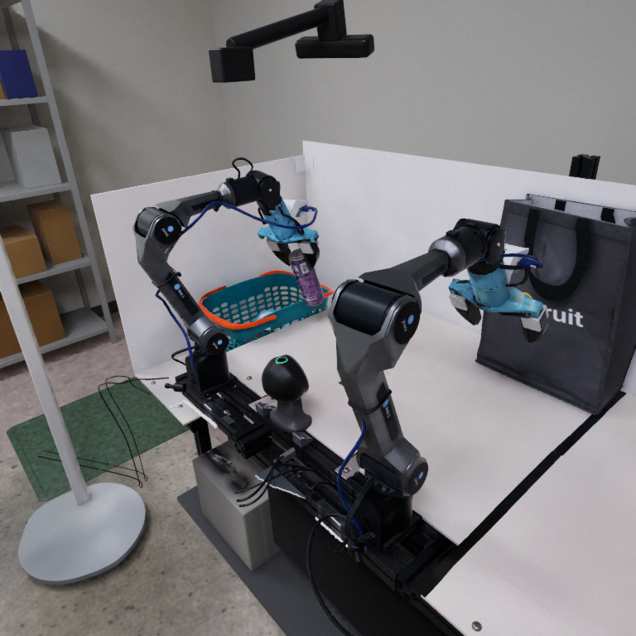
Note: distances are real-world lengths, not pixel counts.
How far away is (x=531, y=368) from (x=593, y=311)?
20.5 cm

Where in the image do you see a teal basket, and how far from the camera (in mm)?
(221, 295), 1574 mm

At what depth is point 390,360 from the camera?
60.6 centimetres

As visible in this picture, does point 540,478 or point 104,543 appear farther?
point 104,543

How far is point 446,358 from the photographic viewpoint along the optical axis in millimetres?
1282

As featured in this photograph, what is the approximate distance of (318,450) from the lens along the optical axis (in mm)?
1019

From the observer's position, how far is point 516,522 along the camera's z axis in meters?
0.834

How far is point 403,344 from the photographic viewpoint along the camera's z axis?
2.009 ft

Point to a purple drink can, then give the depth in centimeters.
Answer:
[309,275], 130.7 centimeters

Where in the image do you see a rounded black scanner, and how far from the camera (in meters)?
[290,375], 0.993 meters

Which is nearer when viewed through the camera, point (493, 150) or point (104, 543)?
point (104, 543)

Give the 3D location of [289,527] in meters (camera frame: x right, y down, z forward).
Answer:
(-0.060, 0.442, 1.074)

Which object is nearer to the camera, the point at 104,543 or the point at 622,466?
the point at 622,466

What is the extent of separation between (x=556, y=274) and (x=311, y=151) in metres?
0.921

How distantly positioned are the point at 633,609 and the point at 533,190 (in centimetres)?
81.7

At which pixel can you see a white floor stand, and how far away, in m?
[55, 548], 1.718 m

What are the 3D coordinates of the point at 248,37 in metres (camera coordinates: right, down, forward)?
(-0.091, -0.363, 0.657)

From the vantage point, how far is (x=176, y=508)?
6.262ft

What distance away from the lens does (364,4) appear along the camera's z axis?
233.5 cm

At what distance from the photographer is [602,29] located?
5.455 ft

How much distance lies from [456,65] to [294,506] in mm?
1883
